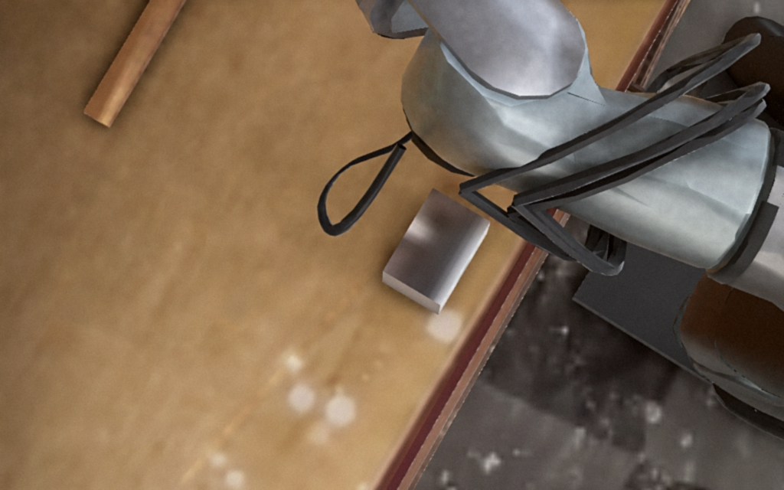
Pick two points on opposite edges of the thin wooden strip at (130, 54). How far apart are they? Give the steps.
Physical size ≈ 1.7 cm
Opposite edges: (121, 48), (147, 64)
Size in the image = √((147 − 121)² + (64 − 48)²) = 31 px
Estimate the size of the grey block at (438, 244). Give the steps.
Physical size ≈ 5.9 cm
Opposite edges: (408, 297), (462, 205)
Size in the image = √((462 − 408)² + (297 − 205)²) = 107 px
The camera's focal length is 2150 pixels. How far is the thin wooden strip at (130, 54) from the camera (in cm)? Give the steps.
Depth = focal length × physical size / size in the image = 2150 × 1.7 / 31 = 117.9 cm
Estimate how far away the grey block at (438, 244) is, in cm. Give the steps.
Depth = focal length × physical size / size in the image = 2150 × 5.9 / 107 = 118.6 cm
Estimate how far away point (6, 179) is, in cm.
117.0
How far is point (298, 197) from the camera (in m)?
1.17
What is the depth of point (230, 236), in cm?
116.4
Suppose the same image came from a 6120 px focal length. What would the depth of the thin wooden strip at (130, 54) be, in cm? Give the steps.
Depth = focal length × physical size / size in the image = 6120 × 1.7 / 31 = 335.6 cm
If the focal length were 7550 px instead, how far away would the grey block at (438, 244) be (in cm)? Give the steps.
Depth = focal length × physical size / size in the image = 7550 × 5.9 / 107 = 416.3 cm
